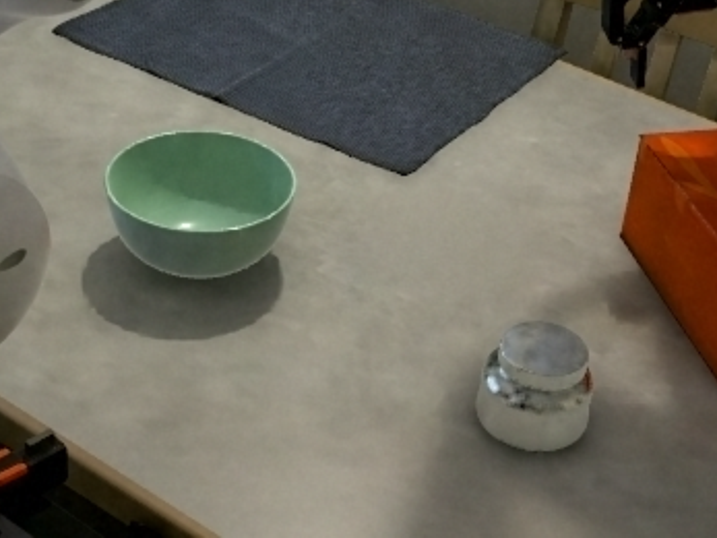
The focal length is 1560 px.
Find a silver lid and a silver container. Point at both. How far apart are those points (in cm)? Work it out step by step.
Silver lid: at (556, 369), depth ≈ 108.9 cm
Silver container: at (513, 400), depth ≈ 109.1 cm
Offset across the image ≈ 3.7 cm
Depth offset = 109.1 − 108.9 = 0.2 cm
Distance = √(offset across the image² + depth offset²) = √(3.7² + 0.2²) = 3.7 cm
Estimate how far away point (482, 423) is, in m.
1.121
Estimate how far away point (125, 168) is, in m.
1.263
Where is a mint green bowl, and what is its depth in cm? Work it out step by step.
Pixel: (151, 197)
Edge pixels: (107, 203), (293, 203)
Apparent size = 293 − 107 = 186 px
Real size ≈ 14.2 cm
Distance = focal length × real size / apparent size = 1560 × 14.2 / 186 = 119.1 cm
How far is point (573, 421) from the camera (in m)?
1.102
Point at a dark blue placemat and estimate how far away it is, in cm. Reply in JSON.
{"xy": [391, 67], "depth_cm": 157.7}
